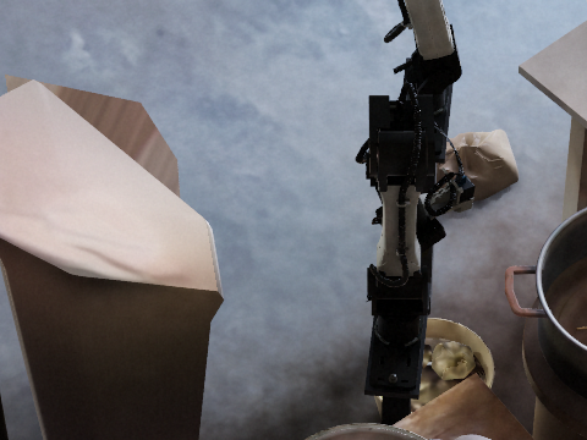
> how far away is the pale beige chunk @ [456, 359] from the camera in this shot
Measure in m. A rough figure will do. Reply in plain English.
Maybe 4.4 metres.
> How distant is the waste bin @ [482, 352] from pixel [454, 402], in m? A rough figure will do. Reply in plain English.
Just about 0.6 metres.
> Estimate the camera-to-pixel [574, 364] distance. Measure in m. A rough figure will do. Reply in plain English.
Depth: 3.8 metres.
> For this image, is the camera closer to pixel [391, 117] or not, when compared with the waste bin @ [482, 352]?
yes
